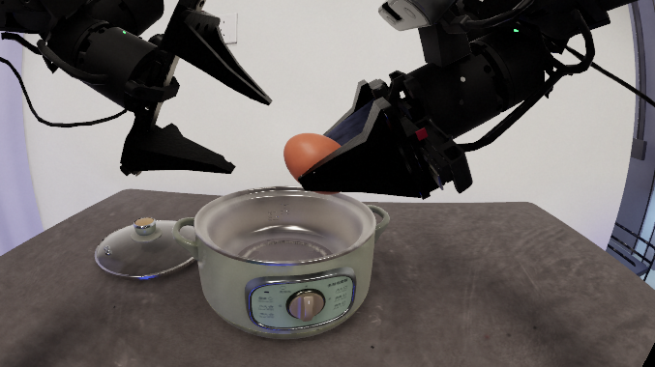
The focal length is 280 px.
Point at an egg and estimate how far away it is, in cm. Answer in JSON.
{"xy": [306, 150], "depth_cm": 19.1}
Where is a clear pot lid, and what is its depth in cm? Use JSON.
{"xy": [144, 249], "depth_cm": 44.0}
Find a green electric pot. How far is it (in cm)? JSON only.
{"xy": [278, 275], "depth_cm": 25.4}
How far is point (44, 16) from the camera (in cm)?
13.9
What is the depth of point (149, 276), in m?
0.393
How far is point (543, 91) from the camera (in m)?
0.130
